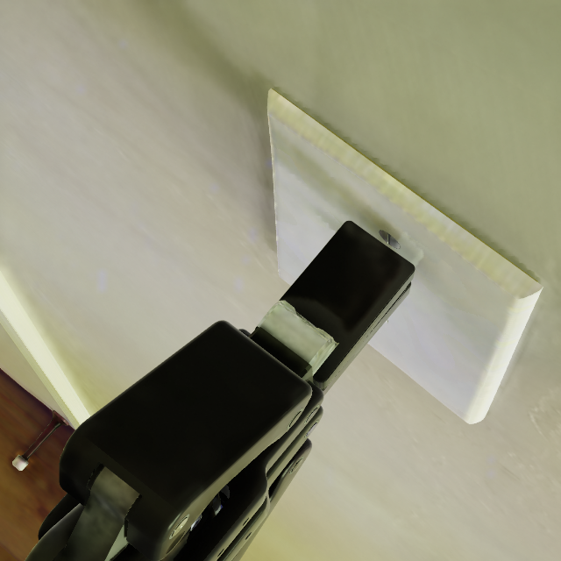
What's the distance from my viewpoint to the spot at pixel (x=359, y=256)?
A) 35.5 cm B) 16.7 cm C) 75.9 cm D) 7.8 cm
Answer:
A
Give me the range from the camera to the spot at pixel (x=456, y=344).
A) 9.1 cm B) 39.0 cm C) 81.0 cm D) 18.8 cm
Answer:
B
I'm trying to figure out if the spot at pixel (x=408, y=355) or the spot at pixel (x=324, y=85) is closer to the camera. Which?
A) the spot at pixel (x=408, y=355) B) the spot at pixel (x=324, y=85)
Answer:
B
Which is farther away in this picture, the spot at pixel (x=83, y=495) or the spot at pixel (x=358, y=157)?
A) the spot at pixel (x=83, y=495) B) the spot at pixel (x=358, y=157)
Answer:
B
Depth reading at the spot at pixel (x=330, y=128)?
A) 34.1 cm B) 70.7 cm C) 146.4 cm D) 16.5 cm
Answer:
A
